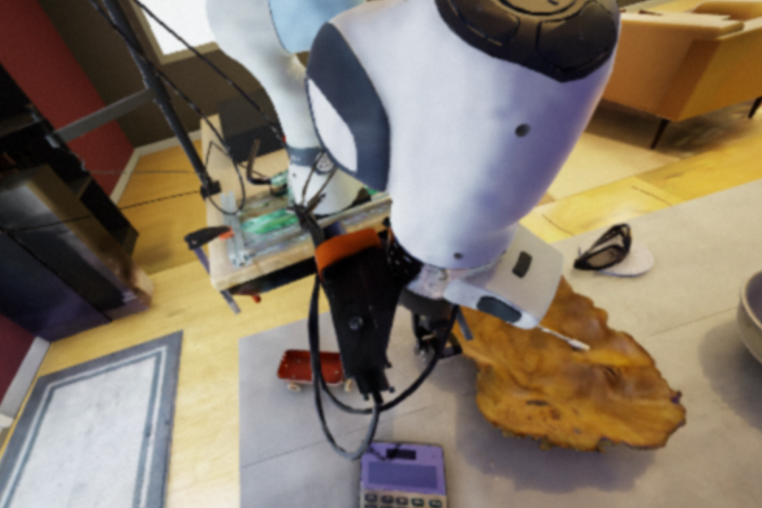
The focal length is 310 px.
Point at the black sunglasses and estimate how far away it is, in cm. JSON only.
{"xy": [595, 258], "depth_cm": 52.1}
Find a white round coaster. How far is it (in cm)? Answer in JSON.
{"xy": [638, 252], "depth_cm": 54.2}
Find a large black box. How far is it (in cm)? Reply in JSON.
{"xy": [98, 280], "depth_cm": 161.4}
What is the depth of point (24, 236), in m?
1.378
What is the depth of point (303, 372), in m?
0.479
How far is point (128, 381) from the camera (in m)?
1.497
